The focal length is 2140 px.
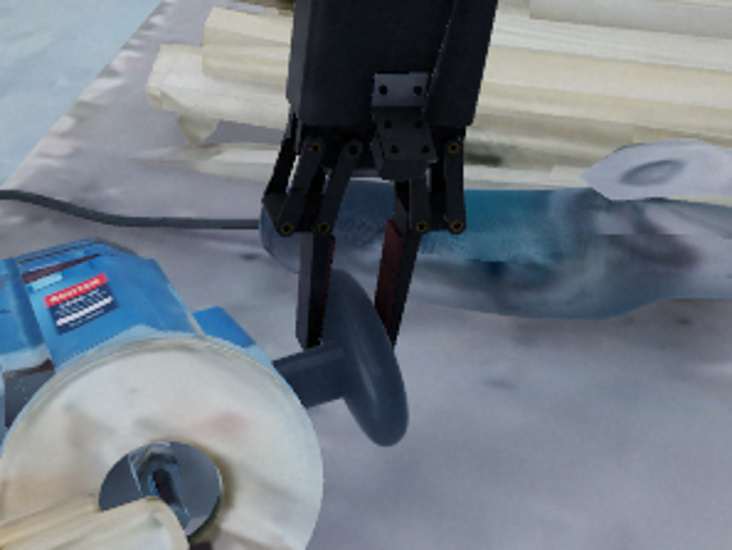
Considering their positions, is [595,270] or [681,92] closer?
[595,270]

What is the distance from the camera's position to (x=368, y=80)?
105.5 centimetres

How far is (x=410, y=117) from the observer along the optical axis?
3.478ft

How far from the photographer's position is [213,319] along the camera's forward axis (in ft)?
3.804

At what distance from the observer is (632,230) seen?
1221 mm

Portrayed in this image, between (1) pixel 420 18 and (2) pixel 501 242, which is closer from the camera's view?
(1) pixel 420 18

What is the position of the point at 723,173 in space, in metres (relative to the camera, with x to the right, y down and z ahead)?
(0.201, -0.057, 1.203)

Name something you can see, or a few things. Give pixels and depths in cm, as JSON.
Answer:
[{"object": "angle grinder", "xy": [536, 272], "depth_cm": 124.0}, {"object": "blue plunge router", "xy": [154, 445], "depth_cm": 105.8}]

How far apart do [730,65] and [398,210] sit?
1.095 feet

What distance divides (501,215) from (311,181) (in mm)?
178

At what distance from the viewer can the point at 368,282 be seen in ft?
4.239

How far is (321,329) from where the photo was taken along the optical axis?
3.719 ft

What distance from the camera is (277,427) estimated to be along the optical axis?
1029 mm

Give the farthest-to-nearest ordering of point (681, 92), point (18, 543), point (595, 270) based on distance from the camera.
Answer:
point (681, 92), point (595, 270), point (18, 543)

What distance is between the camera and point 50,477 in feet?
3.302

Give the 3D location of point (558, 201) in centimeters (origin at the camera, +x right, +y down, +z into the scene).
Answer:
(11.2, -4.3, 124.6)

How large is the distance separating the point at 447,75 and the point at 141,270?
8.95 inches

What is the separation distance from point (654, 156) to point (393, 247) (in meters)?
0.193
